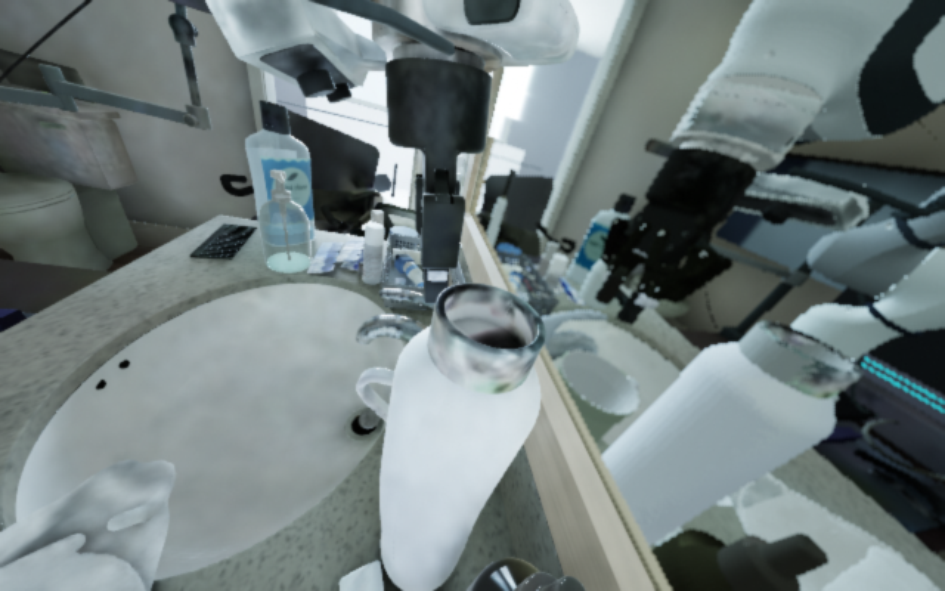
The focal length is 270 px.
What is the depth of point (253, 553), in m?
0.213
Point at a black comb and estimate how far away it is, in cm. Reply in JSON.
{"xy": [234, 238], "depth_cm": 56.9}
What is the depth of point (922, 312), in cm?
7.8
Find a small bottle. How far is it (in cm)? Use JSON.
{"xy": [372, 275], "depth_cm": 54.0}
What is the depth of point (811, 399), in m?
0.097
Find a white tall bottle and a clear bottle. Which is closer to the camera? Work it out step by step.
White tall bottle: at (461, 376), depth ≈ 10.3 cm
Clear bottle: at (296, 256), depth ≈ 50.5 cm
Comparison: 10.3 < 50.5
Closer: white tall bottle
